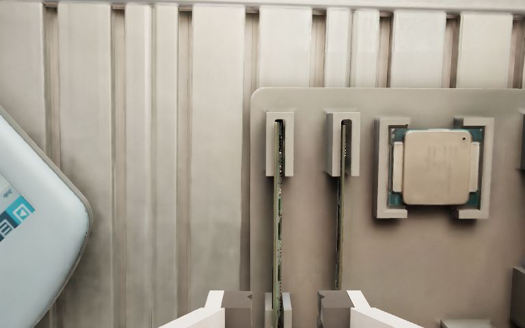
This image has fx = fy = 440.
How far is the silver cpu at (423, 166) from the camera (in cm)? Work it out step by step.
True span ~ 5.2 cm
Edges: (389, 166), (479, 167)
Span in pixels = sqrt((479 - 389)**2 + (167 - 166)**2) = 90 px
Depth = focal length * true span / span in pixels = 440 * 5.2 / 90 = 25.4 cm
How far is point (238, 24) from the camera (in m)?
0.264
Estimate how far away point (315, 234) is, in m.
0.270
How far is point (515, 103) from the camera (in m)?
0.263
